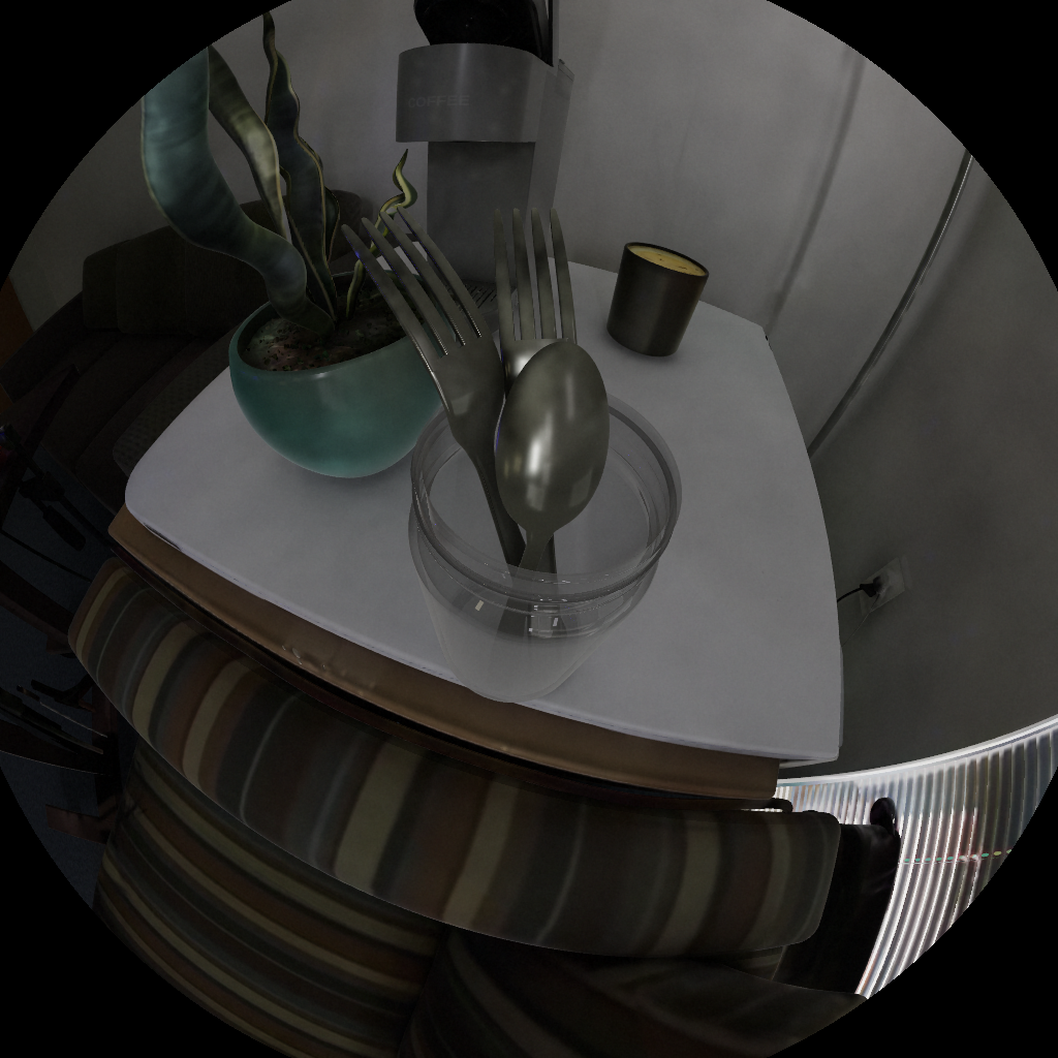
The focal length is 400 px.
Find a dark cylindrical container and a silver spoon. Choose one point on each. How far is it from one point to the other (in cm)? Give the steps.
Dark cylindrical container: at (659, 315), depth: about 33.3 cm
Silver spoon: at (556, 459), depth: about 10.6 cm
Difference across the image: about 22.1 cm
Depth difference = 33.3 - 10.6 = 22.7 cm
Distance = sqrt(difference across the image^2 + depth difference^2) = sqrt(22.1^2 + 22.7^2) = 31.7 cm
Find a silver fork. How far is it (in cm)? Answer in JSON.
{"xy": [480, 368], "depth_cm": 9.6}
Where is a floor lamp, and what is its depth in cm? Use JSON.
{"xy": [814, 445], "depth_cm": 49.3}
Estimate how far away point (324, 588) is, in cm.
20.8
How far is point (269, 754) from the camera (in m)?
0.186
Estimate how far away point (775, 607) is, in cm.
23.4
